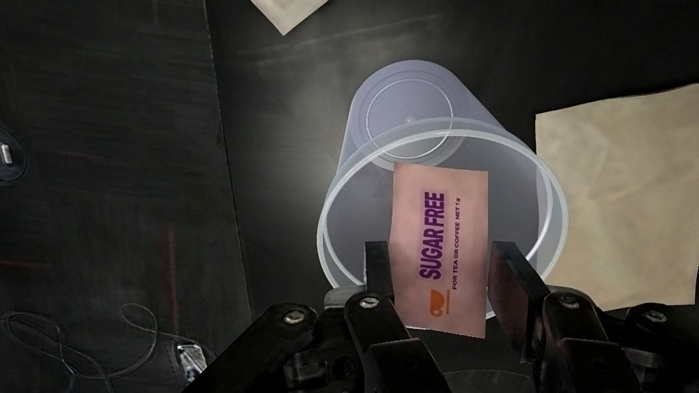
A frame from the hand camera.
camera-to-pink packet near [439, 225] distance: 18.0 cm
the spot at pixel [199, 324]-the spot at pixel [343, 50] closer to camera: the spot at pixel [343, 50]
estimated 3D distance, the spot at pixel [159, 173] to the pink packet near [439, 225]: 140.1 cm
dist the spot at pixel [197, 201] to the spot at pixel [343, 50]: 132.8 cm
